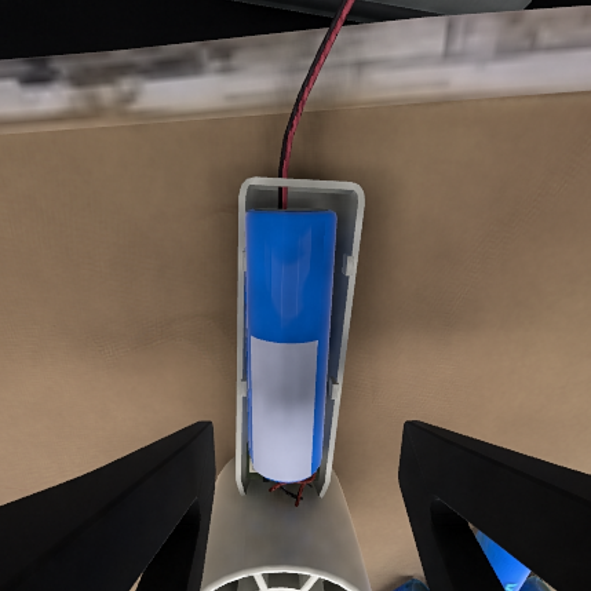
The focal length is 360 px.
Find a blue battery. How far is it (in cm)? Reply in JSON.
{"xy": [276, 306], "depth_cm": 8.4}
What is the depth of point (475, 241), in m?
0.105
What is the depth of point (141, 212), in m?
0.101
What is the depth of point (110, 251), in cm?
10.6
